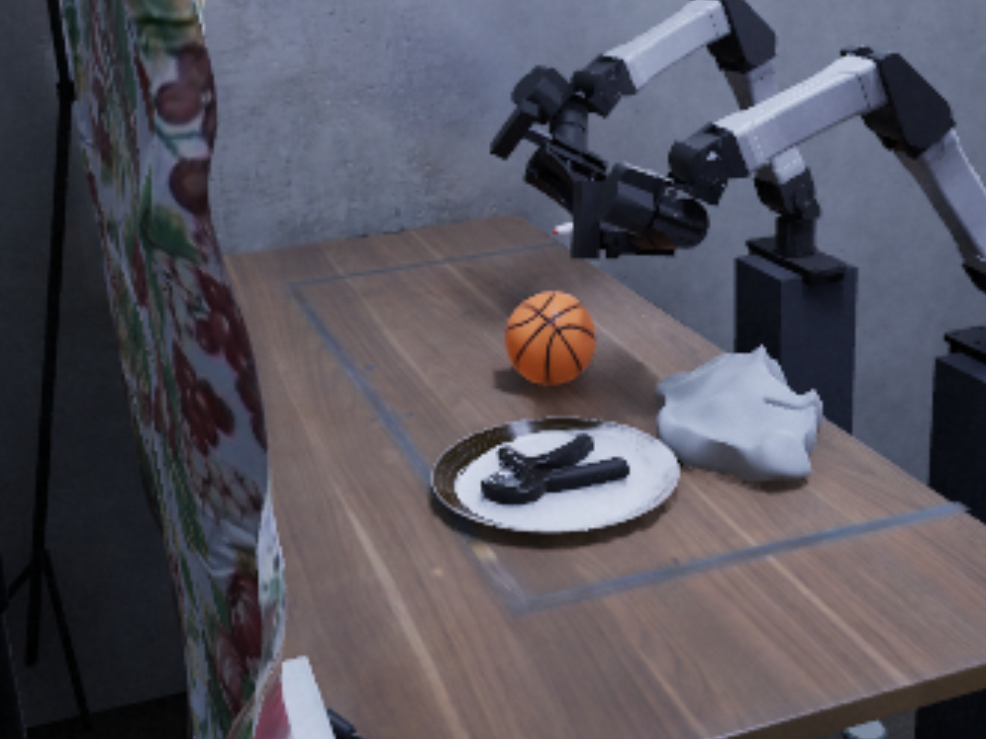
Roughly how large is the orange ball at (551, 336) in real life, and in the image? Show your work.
Physical span ≈ 11.5 cm
Opposite edges: (518, 370), (583, 305)
Span in the image = sqrt((583 - 518)^2 + (370 - 305)^2) = 92 px
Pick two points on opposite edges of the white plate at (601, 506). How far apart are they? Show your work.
Physical span ≈ 26.3 cm
Opposite edges: (431, 474), (680, 474)
Span in the image = 680 - 431 = 249 px
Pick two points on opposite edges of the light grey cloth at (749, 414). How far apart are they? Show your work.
Physical span ≈ 18.2 cm
Opposite edges: (656, 422), (822, 408)
Span in the image = sqrt((822 - 656)^2 + (422 - 408)^2) = 167 px
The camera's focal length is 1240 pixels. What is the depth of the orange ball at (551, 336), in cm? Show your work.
Distance from the camera = focal length * physical span / span in the image = 1240 * 11.5 / 92 = 155.0 cm
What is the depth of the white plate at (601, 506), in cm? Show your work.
Distance from the camera = focal length * physical span / span in the image = 1240 * 26.3 / 249 = 131.0 cm
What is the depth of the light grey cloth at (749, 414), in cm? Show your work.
Distance from the camera = focal length * physical span / span in the image = 1240 * 18.2 / 167 = 135.1 cm
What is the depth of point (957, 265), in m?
2.740
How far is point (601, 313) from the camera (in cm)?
182.5
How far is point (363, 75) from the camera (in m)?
2.228
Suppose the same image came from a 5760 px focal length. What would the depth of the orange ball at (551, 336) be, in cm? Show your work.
Distance from the camera = focal length * physical span / span in the image = 5760 * 11.5 / 92 = 720.0 cm
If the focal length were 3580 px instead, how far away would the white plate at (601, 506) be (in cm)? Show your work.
Distance from the camera = focal length * physical span / span in the image = 3580 * 26.3 / 249 = 378.1 cm
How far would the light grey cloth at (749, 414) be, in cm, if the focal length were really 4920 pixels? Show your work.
Distance from the camera = focal length * physical span / span in the image = 4920 * 18.2 / 167 = 536.2 cm
